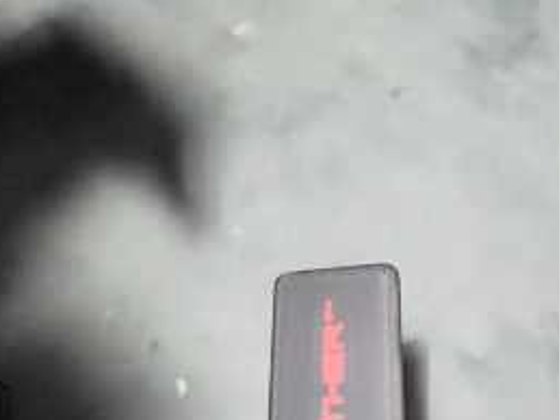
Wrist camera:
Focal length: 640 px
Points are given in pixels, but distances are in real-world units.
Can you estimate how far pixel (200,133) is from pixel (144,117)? approx 0.7 inches
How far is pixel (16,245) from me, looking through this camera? Looks like 7.4 inches.
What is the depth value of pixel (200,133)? About 7.6 inches from the camera.
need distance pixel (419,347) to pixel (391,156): About 2.2 inches.
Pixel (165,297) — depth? It's about 6.9 inches away.
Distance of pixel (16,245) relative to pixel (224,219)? Straight line: 2.2 inches.
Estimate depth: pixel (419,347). The camera is 6.2 inches from pixel (419,347).
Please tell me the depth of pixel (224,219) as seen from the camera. I'd estimate 7.1 inches.
